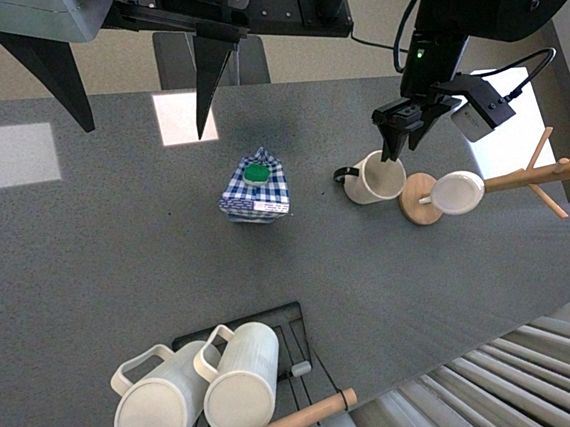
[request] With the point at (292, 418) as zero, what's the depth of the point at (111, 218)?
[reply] By about 5.8 in.
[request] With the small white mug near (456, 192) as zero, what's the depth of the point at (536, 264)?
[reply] By about 8.7 in.
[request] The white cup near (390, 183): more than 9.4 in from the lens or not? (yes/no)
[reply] yes
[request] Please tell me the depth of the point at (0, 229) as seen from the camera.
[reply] The point at (0, 229) sits about 13.7 in away.
